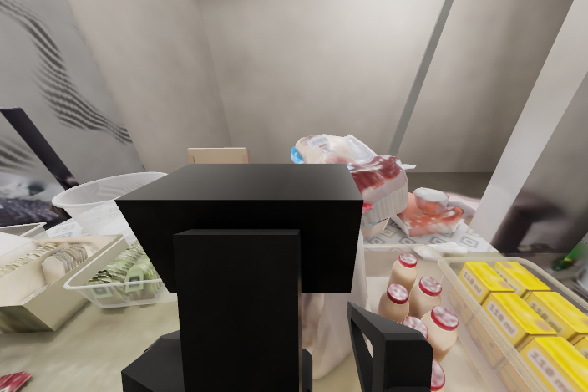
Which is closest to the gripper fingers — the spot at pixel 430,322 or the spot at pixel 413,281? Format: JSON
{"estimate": "spot at pixel 430,322"}

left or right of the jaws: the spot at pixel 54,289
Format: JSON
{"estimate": "left"}

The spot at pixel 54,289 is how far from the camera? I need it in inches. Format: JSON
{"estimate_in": 11.1}

